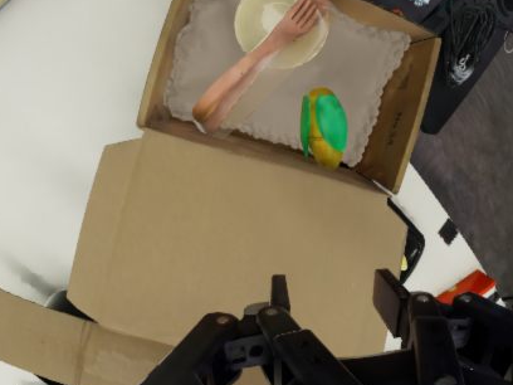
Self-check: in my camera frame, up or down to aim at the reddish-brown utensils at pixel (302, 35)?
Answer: Up
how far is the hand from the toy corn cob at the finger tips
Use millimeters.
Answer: 166 mm
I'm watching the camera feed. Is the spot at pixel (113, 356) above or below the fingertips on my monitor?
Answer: Below
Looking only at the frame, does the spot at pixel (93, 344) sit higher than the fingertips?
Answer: No
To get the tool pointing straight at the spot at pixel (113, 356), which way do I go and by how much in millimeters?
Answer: Left 151 mm; down 82 mm
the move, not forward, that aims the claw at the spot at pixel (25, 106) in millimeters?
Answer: Left 320 mm; up 125 mm
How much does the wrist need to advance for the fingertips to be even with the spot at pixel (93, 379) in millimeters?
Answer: 14 mm
